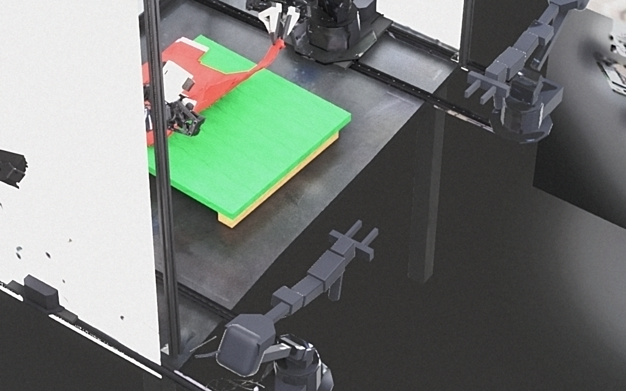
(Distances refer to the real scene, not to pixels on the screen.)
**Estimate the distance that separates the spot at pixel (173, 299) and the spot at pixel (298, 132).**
Approximately 0.70 m

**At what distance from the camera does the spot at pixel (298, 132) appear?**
Approximately 4.50 m

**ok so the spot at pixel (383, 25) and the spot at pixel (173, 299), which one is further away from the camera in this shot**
The spot at pixel (383, 25)

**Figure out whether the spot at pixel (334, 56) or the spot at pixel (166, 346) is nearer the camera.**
The spot at pixel (166, 346)

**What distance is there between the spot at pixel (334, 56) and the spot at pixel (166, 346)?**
Approximately 1.00 m

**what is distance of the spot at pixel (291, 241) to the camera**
Approximately 4.35 m

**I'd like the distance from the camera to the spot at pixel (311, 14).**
Approximately 4.77 m

